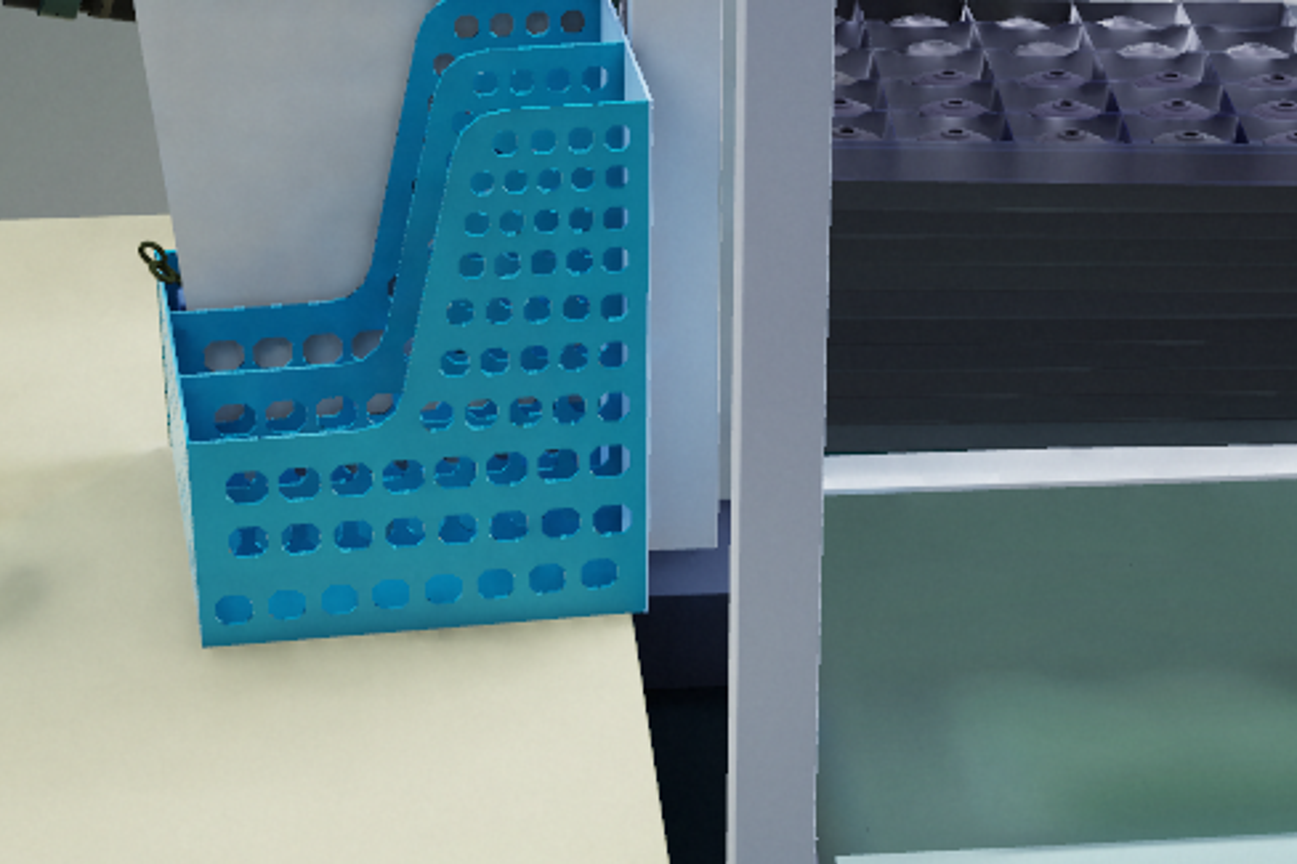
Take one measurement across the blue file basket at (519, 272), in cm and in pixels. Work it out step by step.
Physical size ≈ 28.4 cm
Edge pixels: (399, 119), (438, 629)
Size in the image = √((438 - 399)² + (629 - 119)²) = 511 px
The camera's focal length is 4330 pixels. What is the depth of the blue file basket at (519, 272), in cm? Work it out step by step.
Depth = focal length × physical size / size in the image = 4330 × 28.4 / 511 = 240.6 cm
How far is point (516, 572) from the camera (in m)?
2.371
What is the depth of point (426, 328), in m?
2.284
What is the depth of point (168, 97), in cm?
236.8
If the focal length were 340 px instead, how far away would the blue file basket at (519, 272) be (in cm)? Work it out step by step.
Depth = focal length × physical size / size in the image = 340 × 28.4 / 511 = 18.9 cm
